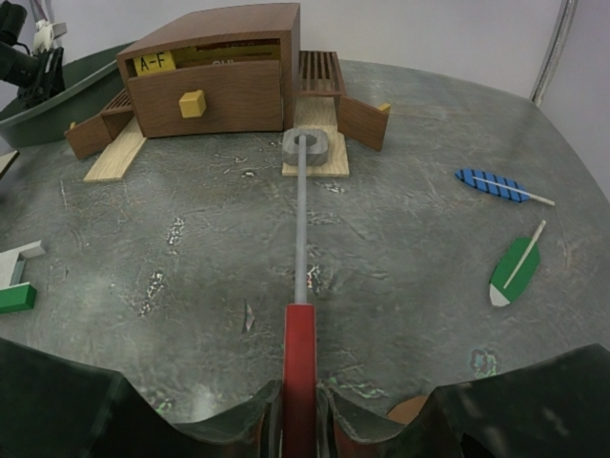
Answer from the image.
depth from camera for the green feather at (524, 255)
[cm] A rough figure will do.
20 centimeters
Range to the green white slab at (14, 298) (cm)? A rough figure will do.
15 centimeters
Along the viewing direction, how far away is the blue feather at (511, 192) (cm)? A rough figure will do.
24 centimeters
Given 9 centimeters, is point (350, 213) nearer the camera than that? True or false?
False
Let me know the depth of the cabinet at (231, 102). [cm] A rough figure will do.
26 centimeters
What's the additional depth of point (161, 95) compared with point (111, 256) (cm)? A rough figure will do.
5 centimeters
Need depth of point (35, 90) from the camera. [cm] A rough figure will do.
28 centimeters
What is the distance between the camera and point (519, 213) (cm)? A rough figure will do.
23 centimeters
